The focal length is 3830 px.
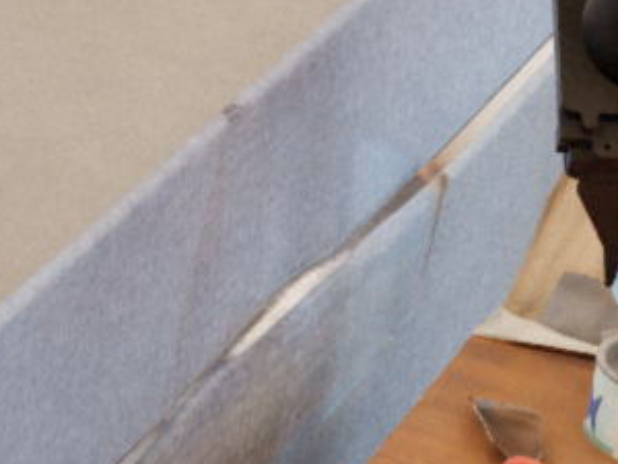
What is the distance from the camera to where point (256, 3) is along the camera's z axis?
1.840 meters

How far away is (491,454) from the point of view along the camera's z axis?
1.460 meters

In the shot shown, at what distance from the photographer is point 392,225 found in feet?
5.262

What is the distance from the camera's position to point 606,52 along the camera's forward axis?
1383mm

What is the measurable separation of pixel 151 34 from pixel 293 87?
0.297 m

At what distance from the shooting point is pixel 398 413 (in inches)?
66.33

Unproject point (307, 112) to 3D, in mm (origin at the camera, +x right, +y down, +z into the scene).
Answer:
(0, -47, 1513)

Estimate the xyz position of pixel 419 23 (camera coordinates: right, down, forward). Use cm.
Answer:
(4.8, -9.0, 165.4)

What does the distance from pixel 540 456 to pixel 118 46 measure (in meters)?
0.388

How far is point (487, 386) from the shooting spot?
151.8 cm

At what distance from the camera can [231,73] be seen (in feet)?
5.724

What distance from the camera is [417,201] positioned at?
1632 millimetres

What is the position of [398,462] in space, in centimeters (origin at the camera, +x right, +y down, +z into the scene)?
(3.4, 8.7, 144.0)

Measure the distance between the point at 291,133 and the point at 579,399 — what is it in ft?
0.517

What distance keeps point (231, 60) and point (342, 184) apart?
20.7 cm

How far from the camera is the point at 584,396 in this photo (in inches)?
60.04
